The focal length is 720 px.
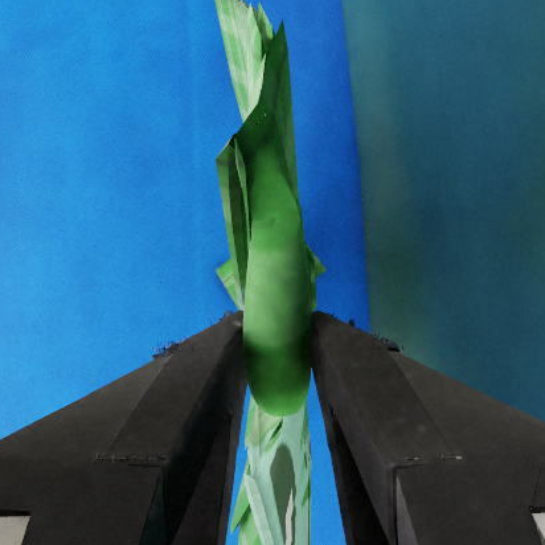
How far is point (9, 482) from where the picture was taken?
82 mm

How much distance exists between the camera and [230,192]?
16.0 centimetres

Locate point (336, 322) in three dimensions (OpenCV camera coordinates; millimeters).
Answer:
(13, 9, 144)

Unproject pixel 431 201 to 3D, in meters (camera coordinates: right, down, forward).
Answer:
(0.136, -0.063, 0.609)

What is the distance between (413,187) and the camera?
63.6 cm

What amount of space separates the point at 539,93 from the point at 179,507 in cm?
39.8

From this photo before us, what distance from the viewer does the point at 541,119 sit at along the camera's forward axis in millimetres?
423

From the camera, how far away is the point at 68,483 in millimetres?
81

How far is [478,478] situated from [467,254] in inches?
19.39

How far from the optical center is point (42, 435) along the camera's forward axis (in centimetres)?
9.2

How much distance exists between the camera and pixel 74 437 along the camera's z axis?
91mm

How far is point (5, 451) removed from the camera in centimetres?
8.7

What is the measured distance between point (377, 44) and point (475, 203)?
0.230 meters
